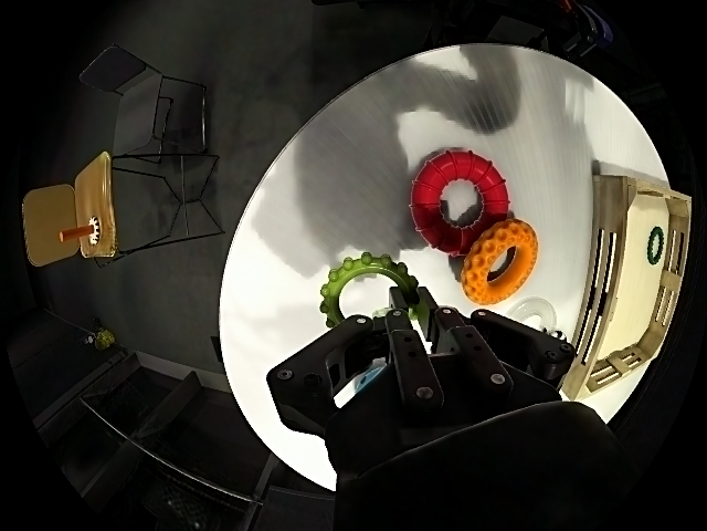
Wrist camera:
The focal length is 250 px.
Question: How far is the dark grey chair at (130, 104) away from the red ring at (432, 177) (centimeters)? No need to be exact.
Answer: around 168 centimeters

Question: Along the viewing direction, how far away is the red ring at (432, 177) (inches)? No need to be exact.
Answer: around 7 inches

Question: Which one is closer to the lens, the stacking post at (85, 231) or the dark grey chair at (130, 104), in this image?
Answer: the stacking post

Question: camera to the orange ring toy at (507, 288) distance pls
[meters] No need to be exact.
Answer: around 0.20 meters

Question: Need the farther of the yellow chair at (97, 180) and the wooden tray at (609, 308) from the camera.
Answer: the yellow chair

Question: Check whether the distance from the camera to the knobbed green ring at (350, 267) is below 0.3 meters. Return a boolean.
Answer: true

